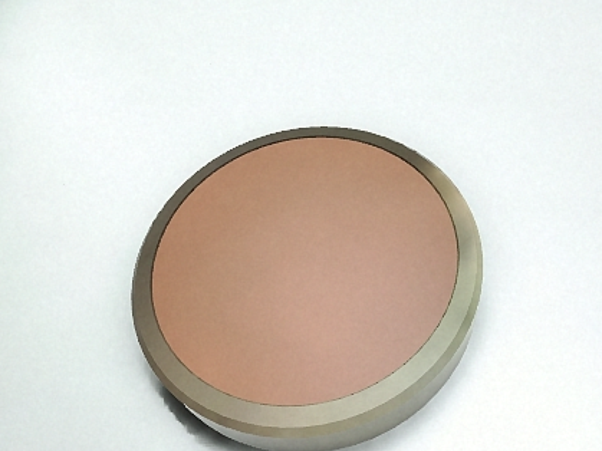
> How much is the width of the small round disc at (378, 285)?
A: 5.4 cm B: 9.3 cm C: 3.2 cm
A: 5.4 cm
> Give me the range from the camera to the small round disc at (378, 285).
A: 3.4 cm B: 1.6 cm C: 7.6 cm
C: 7.6 cm
